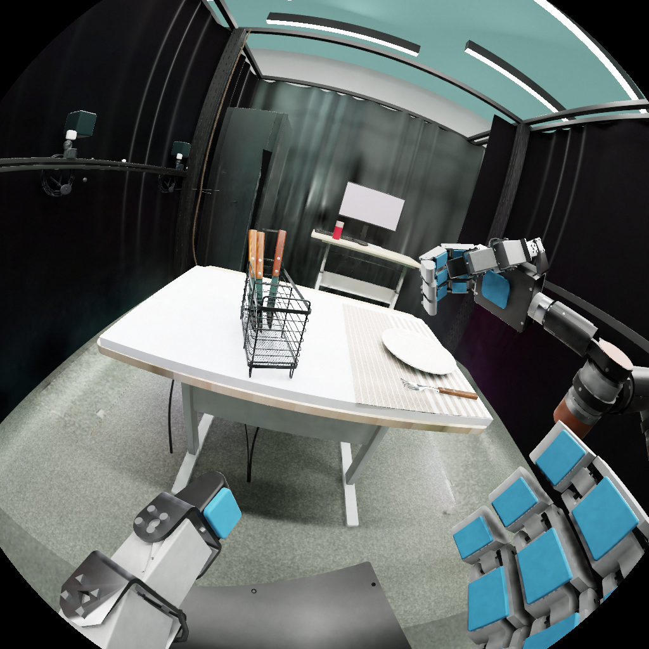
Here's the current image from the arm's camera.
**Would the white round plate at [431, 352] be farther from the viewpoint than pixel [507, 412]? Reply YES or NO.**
NO

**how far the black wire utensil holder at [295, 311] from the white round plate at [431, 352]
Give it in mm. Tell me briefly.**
approx 440mm

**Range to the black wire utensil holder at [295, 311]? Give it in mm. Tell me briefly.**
About 374mm.

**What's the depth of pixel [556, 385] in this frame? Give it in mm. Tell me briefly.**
Pixel [556, 385] sits about 1061mm away.

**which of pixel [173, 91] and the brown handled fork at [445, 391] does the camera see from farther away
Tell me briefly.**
Pixel [173, 91], by depth.

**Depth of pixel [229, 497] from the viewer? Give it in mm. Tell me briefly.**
The camera is 98mm from pixel [229, 497].

